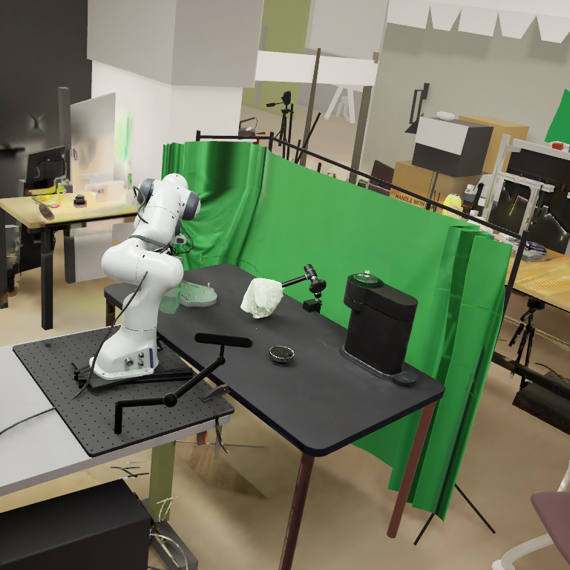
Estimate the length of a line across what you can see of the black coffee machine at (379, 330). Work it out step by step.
True size ≈ 34.8 cm
Edge pixels: (379, 279), (379, 375)
Size in the image = 375 - 279 = 96 px
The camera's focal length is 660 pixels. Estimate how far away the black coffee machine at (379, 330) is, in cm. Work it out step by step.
Depth = focal length * true size / size in the image = 660 * 34.8 / 96 = 239.2 cm
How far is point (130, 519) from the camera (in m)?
2.06
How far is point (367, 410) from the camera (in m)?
2.16
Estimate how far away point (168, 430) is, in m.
1.90
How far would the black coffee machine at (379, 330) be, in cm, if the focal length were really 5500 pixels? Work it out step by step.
Depth = focal length * true size / size in the image = 5500 * 34.8 / 96 = 1993.7 cm
